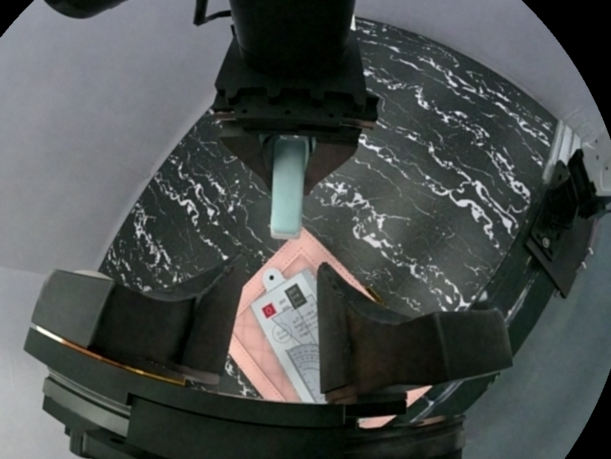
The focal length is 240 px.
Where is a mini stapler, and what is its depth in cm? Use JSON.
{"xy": [292, 194], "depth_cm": 15.4}
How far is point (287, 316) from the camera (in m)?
0.256
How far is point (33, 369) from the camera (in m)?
0.288
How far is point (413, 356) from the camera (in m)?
0.039
